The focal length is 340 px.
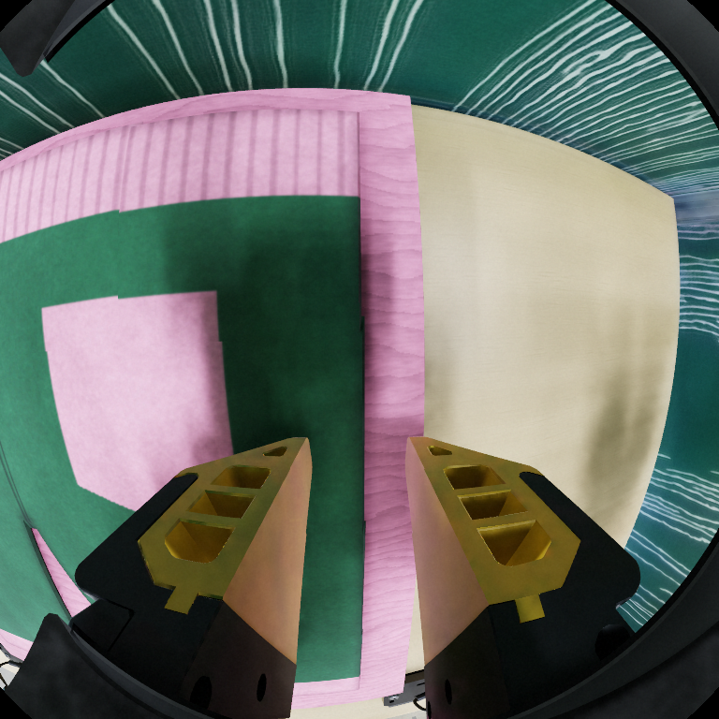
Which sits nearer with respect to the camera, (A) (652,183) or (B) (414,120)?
(B) (414,120)

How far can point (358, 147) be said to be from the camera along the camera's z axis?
9.1 cm

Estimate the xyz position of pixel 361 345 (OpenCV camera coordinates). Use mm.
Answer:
(1, -4, 102)

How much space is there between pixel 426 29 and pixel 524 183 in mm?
121

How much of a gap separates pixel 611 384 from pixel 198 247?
0.993 feet

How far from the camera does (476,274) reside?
0.609 ft

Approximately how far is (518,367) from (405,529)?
0.133 m

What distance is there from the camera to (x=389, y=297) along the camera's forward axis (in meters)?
0.106

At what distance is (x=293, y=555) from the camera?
0.231ft

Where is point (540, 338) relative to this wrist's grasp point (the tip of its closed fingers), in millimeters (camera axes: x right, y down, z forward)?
(123, -41, 108)

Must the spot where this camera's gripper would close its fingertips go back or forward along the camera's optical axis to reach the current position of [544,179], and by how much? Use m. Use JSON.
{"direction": "forward", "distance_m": 0.090}

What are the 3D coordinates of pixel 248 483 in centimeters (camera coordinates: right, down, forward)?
(-2.7, 3.0, 7.5)

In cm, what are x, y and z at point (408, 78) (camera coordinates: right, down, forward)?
(2.7, -15.7, 14.0)

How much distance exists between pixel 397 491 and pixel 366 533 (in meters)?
0.022

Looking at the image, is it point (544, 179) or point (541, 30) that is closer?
point (541, 30)

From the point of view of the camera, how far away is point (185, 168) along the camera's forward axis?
8.1cm

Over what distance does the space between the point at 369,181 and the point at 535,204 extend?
15.2 cm

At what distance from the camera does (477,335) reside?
0.193 metres

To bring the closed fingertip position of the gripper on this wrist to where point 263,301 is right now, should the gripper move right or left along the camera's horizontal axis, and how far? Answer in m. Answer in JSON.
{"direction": "left", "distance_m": 0.027}

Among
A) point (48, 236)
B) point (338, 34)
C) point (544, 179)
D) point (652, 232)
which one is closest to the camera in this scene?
point (48, 236)

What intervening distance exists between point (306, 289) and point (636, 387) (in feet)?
1.030

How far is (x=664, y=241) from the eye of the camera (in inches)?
8.77

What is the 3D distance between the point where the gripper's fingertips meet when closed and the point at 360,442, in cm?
1.2

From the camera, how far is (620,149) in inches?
7.18

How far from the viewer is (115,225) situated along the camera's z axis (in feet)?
0.260

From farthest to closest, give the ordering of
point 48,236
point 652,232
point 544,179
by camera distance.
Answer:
1. point 652,232
2. point 544,179
3. point 48,236

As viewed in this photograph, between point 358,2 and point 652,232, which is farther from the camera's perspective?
point 652,232
